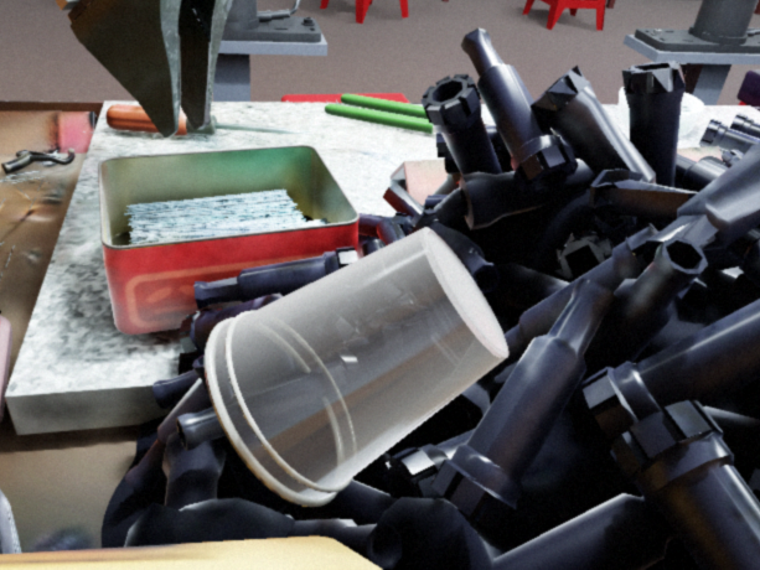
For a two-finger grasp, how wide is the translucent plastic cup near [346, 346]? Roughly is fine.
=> ~5 centimeters.
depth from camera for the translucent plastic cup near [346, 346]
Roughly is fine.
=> ~18 centimeters.
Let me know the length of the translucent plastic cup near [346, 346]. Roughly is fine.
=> ~8 centimeters.
